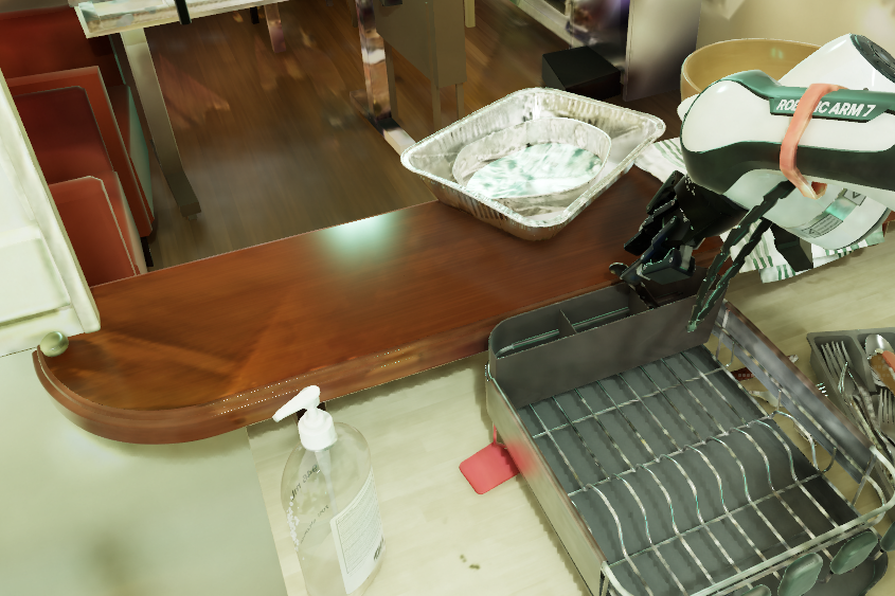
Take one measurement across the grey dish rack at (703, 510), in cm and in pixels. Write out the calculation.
Real size ~ 34.7 cm
Edges: (543, 512), (859, 430)
Apparent size = sqrt((859 - 543)**2 + (512 - 430)**2) = 326 px
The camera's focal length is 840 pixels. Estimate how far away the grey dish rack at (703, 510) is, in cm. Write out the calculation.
Distance = focal length * real size / apparent size = 840 * 34.7 / 326 = 89.4 cm
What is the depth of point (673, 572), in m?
0.85
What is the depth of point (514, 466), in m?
0.97
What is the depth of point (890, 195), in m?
0.51
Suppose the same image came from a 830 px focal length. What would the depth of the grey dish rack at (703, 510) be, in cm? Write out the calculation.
Distance = focal length * real size / apparent size = 830 * 34.7 / 326 = 88.3 cm
